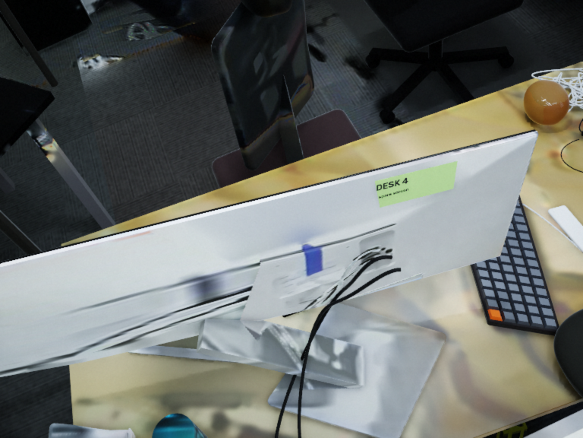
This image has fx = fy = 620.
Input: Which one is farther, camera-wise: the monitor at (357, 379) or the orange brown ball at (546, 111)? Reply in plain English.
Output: That's the orange brown ball.
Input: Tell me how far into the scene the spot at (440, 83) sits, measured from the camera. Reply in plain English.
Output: The spot at (440, 83) sits about 8.8 feet away.
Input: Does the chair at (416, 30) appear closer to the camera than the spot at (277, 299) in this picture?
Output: no
